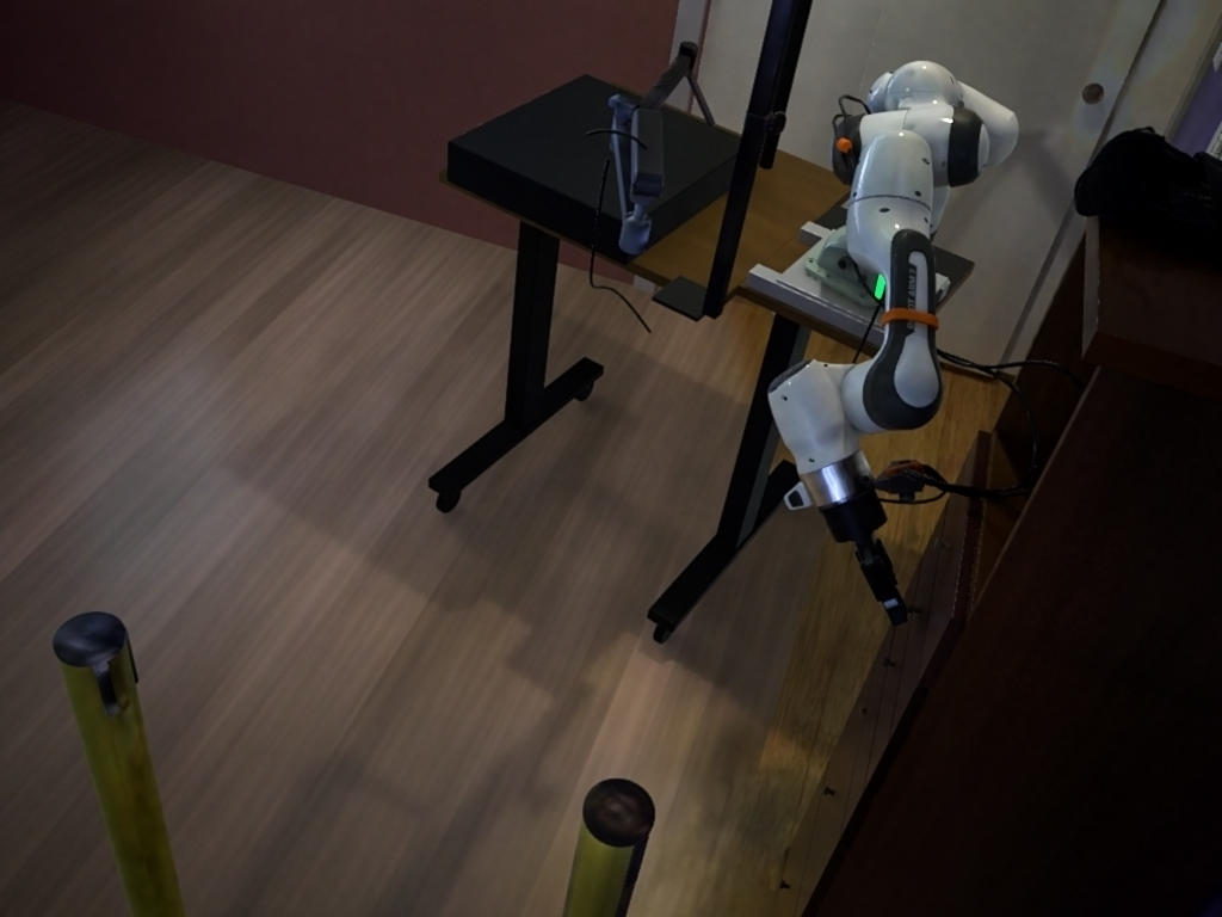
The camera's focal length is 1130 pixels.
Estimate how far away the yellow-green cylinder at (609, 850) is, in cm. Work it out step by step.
Actual size ≈ 7.0 cm
Endpoints: (576, 844), (643, 856)
Size in the image = √((643 - 576)² + (856 - 844)²) = 68 px
Depth = focal length · actual size / size in the image = 1130 · 7.0 / 68 = 116.3 cm
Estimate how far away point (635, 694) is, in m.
2.444
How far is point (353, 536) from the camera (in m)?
2.680
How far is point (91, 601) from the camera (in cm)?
244.7
